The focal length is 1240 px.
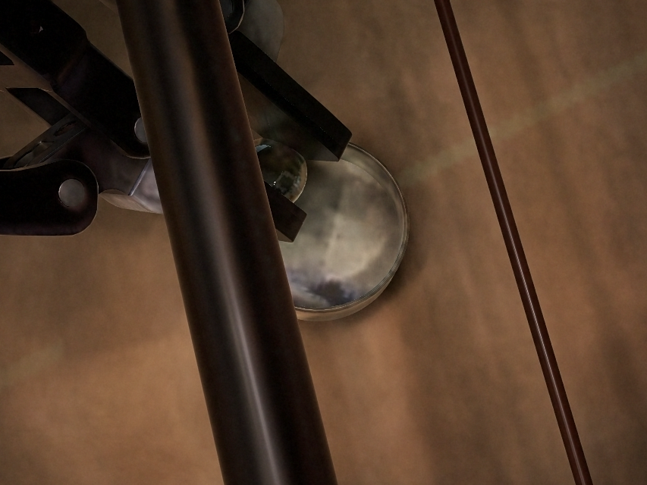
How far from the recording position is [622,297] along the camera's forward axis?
0.31 m

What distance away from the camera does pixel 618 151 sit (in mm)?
321

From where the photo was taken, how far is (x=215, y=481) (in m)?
0.30

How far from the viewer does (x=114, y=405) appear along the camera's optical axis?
300mm

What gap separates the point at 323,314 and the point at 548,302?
0.193 ft

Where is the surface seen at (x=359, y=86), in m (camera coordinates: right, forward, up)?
(0.010, 0.324, 0.041)

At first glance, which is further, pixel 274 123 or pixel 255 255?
pixel 274 123

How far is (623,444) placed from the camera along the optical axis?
0.990ft

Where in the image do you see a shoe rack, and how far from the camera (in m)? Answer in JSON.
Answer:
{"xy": [237, 323], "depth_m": 0.157}

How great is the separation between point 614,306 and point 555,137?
0.153 ft

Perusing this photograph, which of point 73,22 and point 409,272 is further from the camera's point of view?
point 409,272

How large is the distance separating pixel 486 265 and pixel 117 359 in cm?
9.5

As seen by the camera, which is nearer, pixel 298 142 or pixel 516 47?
pixel 298 142

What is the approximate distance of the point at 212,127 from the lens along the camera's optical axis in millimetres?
164

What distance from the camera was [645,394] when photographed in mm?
305

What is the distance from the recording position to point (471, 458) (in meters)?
0.30

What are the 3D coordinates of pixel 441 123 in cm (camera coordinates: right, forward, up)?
(3.1, 32.2, 3.1)

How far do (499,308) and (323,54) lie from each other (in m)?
0.08
